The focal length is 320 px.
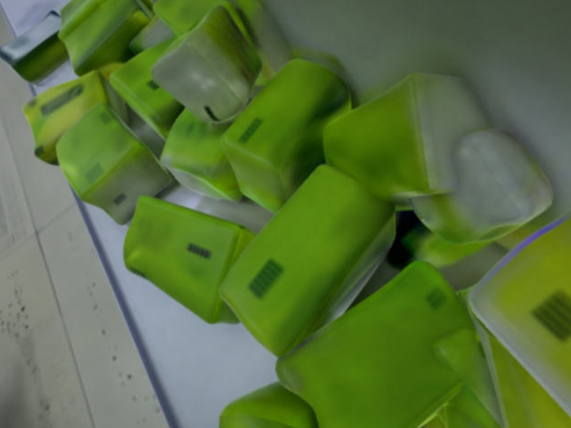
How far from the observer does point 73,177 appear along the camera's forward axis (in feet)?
1.036

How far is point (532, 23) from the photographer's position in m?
0.126

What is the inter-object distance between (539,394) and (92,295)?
514 mm

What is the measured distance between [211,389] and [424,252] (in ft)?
0.654

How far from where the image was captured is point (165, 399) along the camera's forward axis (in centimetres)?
26.0

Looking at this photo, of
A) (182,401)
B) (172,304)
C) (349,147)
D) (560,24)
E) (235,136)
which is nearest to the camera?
(560,24)

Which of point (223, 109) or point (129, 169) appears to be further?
point (129, 169)

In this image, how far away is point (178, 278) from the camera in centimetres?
23.4

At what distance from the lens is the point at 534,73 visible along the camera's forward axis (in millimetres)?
138

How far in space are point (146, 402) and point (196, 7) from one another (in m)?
0.441

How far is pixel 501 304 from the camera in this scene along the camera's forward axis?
112mm

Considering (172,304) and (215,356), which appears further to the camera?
(172,304)

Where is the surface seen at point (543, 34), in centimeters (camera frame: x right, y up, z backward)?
(10.0, 7.0, -12.6)

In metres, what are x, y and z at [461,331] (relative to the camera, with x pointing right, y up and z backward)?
(0.088, -0.059, -0.162)

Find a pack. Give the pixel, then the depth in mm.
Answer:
(204, 73), 230 mm

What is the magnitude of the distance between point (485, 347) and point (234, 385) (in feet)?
0.586

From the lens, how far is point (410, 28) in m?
0.174

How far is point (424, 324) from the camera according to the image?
0.168m
